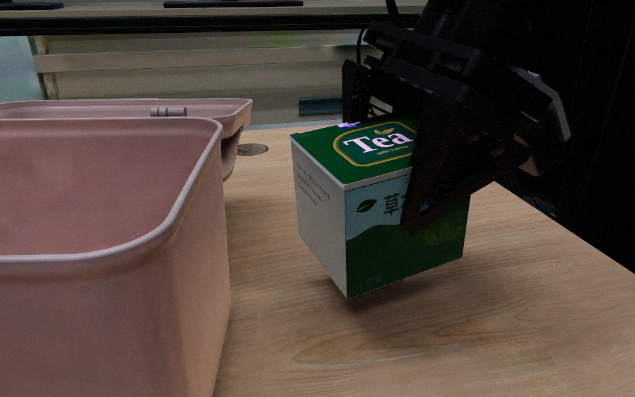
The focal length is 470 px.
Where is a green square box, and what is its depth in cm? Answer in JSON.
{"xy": [356, 231], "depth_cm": 24.7}
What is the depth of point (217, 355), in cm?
25.4
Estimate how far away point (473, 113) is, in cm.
21.7
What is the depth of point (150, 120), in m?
0.271
